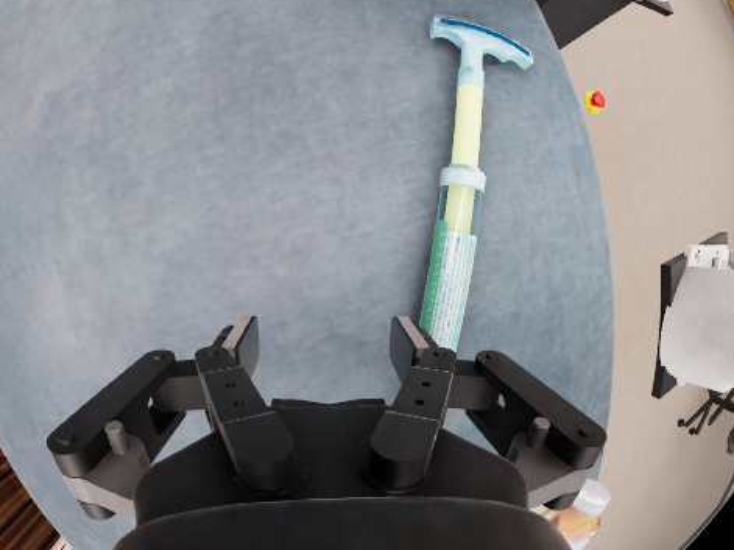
Operator: Horizontally speaking, is the light green tube at pixel x=452, y=273 right of the tool tip? Return a boolean.
Robot: true
Operator: Horizontally speaking, is the spot at pixel x=497, y=35 right of the tool tip? Return a boolean.
Robot: true
Operator: Horizontally speaking, is the spot at pixel x=663, y=287 right of the tool tip? Return a boolean.
Robot: true
Operator: Horizontally speaking, is the spot at pixel x=705, y=290 right of the tool tip? Return a boolean.
Robot: true
Operator: How far is the light green tube at pixel x=452, y=273 from the tool's pointing line, up or down, in the wrist camera image, in centimeters? Roughly is fine.
Robot: up: 2 centimetres
Operator: How far past the fingertips, in the pointing direction, is the light green tube at pixel x=452, y=273, in centimeters? Roughly is fine.
Robot: 5 centimetres
